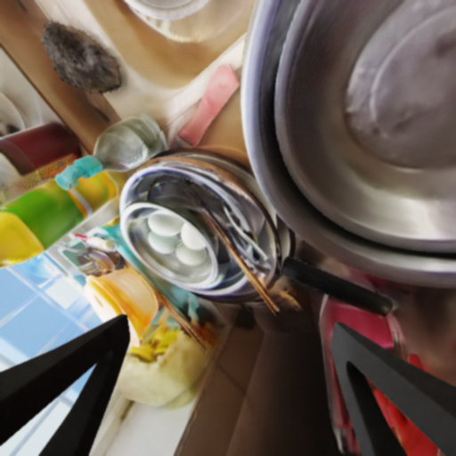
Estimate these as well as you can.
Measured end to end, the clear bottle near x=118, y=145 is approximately 10.3 centimetres.
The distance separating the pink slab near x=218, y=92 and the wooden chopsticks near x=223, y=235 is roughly 19.7 centimetres.
